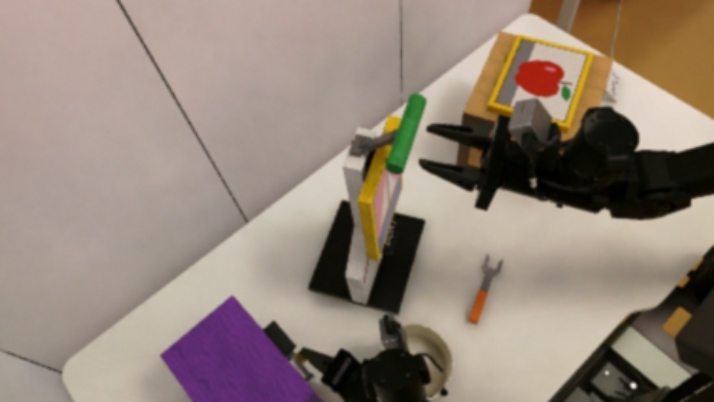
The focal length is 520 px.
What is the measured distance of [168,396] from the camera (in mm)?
829

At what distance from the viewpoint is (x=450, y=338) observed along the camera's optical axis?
83.3 centimetres

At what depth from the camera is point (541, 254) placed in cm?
89.0

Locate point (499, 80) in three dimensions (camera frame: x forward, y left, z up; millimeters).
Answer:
(857, -236, 200)

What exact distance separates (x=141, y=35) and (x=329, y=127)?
418 millimetres

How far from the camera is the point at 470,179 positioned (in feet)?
1.91

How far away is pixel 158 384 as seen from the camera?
33.08 inches

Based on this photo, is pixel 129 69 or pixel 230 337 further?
pixel 230 337

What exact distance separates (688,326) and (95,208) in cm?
69.5

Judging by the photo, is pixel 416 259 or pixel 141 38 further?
pixel 416 259

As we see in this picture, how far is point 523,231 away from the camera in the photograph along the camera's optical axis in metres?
0.91

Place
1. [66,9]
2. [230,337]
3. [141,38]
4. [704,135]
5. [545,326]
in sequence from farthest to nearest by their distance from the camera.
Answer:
1. [704,135]
2. [545,326]
3. [230,337]
4. [141,38]
5. [66,9]

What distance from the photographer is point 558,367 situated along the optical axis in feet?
2.61

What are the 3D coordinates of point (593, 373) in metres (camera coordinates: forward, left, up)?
(0.897, -0.415, -0.303)

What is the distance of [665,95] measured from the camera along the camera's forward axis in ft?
3.39

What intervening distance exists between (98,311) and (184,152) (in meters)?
0.32

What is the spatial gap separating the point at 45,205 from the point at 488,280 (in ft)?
2.17
